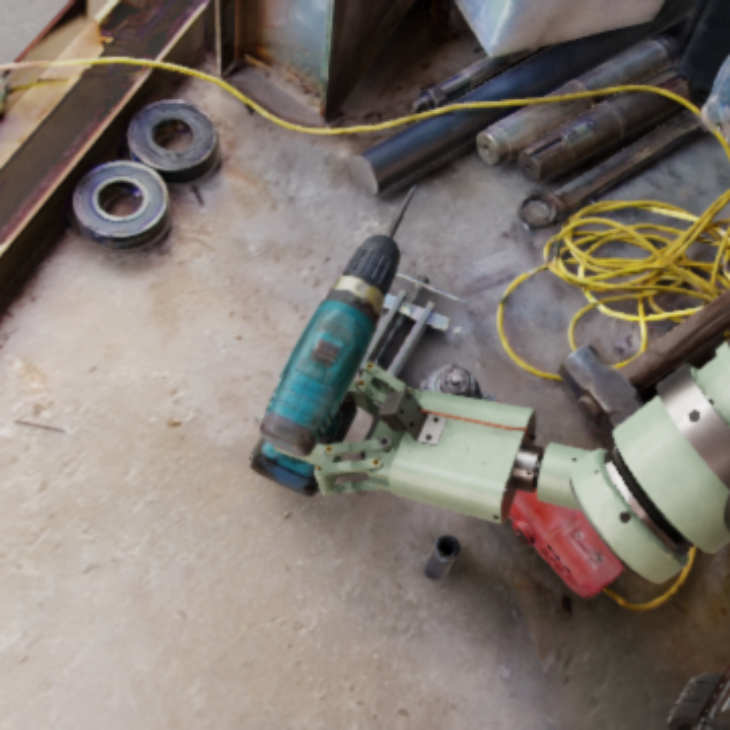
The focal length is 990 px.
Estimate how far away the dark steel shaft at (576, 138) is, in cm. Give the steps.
True size ≈ 19.9 cm
Opposite edges: (519, 170), (660, 93)
Size in pixels = sqrt((660 - 519)^2 + (170 - 93)^2) = 161 px
Distance from the camera = focal length * true size / size in pixels = 990 * 19.9 / 161 = 122.4 cm
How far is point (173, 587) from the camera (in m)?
0.902
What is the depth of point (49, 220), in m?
1.037
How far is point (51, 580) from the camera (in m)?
0.892
